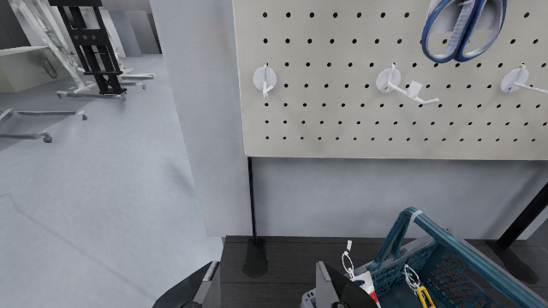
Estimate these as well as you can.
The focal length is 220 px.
Q1. Is it the surface at (376, 228) or the blue crate at (419, 250) that's farther from the camera?
A1. The surface at (376, 228).

Q2. How far does the surface at (357, 226) lie from the point of view of this shot?
A2. 53.5 cm.

Q3. What is the Euclidean distance between the scissors at (463, 19) and the blue crate at (419, 250)?
A3. 34.9 cm.

Q4. Find the distance between the scissors at (463, 19) and the camera.
A4. 19.9 cm.

Q5. is the surface at (221, 74) nearer to camera compared to the surface at (53, 263)
Yes or no?
A5. Yes.

